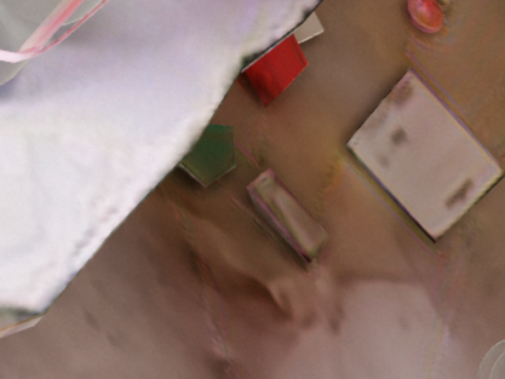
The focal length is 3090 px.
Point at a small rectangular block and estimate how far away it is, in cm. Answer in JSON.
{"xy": [308, 245], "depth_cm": 189.3}
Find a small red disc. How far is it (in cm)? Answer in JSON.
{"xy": [417, 9], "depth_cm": 208.3}
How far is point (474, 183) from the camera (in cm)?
202.3
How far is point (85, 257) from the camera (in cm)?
140.9
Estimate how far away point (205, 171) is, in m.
1.88
